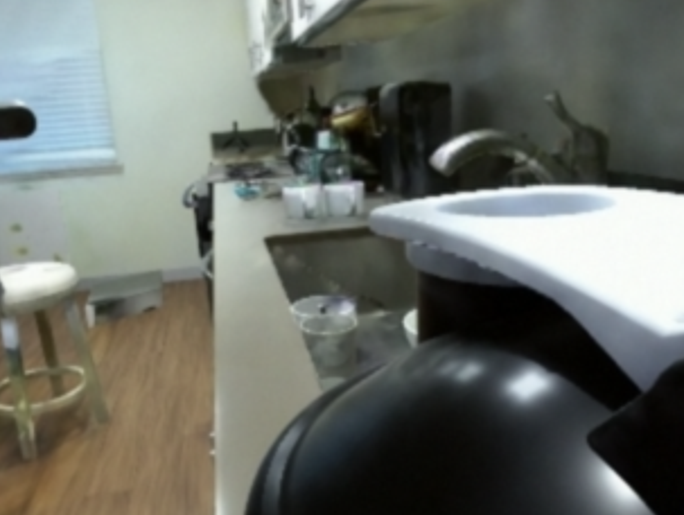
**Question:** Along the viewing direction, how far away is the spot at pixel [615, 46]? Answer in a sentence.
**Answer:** The spot at pixel [615, 46] has a depth from the camera of 98.8 cm.

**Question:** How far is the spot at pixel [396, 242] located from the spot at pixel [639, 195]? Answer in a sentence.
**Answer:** The distance separating the spot at pixel [396, 242] and the spot at pixel [639, 195] is roughly 117.0 cm.

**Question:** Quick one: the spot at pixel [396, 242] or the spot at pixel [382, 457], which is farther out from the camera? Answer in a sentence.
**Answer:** Between the spot at pixel [382, 457] and the spot at pixel [396, 242], the one lying at greater depth is the spot at pixel [396, 242].

